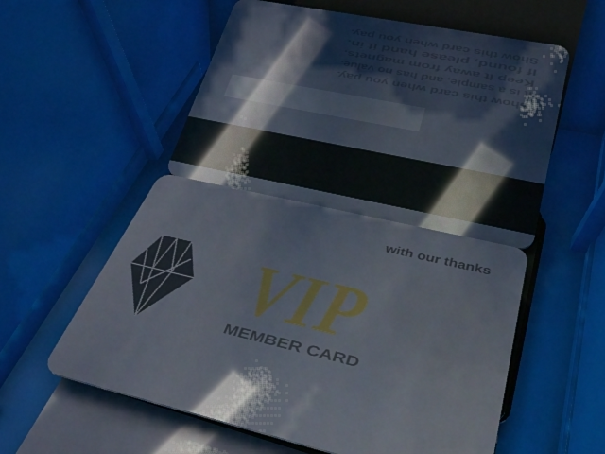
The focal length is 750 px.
<question>Tell me which of the white grey card at 303,91 and the spot at pixel 45,119 sits nearer to the lens.</question>
<answer>Between the white grey card at 303,91 and the spot at pixel 45,119, the one closer to the camera is the spot at pixel 45,119.</answer>
<question>Depth check: which is nearer the camera, the spot at pixel 87,371 or the spot at pixel 353,160?</question>
<answer>Between the spot at pixel 353,160 and the spot at pixel 87,371, the nearer to the camera turns out to be the spot at pixel 87,371.</answer>
<question>How far is the spot at pixel 445,112 from where the picture was taken?</question>
<answer>The image puts the spot at pixel 445,112 at a depth of 173 mm.</answer>
<question>please estimate depth for the spot at pixel 508,294</question>
<answer>Looking through the camera, the spot at pixel 508,294 is about 149 mm away.</answer>
<question>What distance separates the spot at pixel 593,304 from the camera?</question>
<answer>By my estimate, the spot at pixel 593,304 is 147 mm from the camera.</answer>
